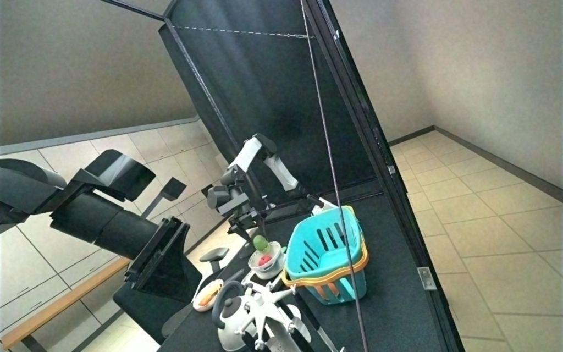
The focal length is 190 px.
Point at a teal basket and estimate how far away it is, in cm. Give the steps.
Position in the image: (335, 259)
Edge pixels: (305, 218), (321, 302)
Apparent size = √((321 − 305)² + (302 − 218)²) = 86 px
Physical size ≈ 23.2 cm
Distance from the camera = focal length × physical size / apparent size = 190 × 23.2 / 86 = 51.3 cm
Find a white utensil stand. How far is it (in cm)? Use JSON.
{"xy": [272, 314], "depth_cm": 23.3}
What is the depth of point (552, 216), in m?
1.118
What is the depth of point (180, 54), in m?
1.124
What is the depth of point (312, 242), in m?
0.600
